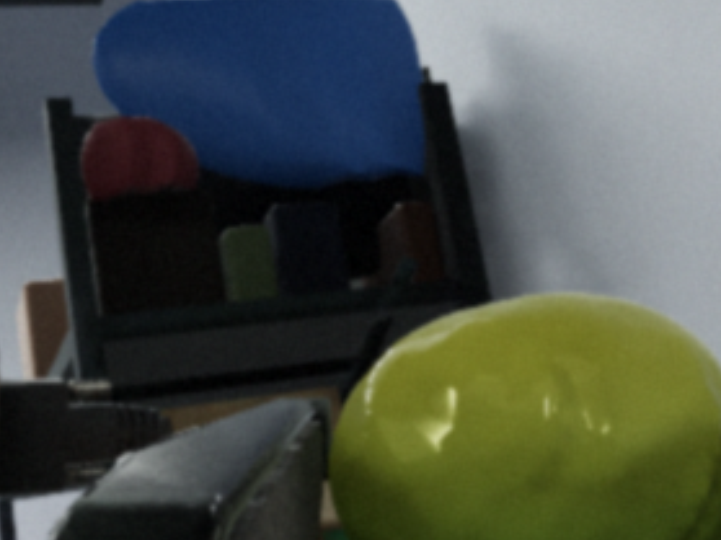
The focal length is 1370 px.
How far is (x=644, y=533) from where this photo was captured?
0.073 meters

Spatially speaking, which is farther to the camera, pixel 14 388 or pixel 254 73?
pixel 254 73

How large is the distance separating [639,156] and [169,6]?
0.626 meters

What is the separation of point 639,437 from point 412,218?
168.4 centimetres

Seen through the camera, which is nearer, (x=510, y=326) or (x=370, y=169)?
(x=510, y=326)

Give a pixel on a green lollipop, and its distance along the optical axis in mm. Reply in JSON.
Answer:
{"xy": [582, 536], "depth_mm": 73}

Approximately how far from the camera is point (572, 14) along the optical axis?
60.70 inches

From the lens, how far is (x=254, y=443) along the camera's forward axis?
0.076 m

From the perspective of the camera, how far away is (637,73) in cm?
141.8

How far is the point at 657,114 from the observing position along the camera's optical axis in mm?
1387

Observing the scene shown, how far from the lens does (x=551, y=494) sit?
2.86 inches

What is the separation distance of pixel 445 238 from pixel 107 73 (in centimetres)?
45.6

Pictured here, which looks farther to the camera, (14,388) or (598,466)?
(14,388)

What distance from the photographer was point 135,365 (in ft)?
5.598

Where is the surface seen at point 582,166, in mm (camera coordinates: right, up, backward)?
(254, 118, -1554)

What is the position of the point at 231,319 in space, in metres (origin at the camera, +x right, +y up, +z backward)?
(-0.147, -0.056, -1.602)

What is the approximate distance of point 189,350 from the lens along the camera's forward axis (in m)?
1.677
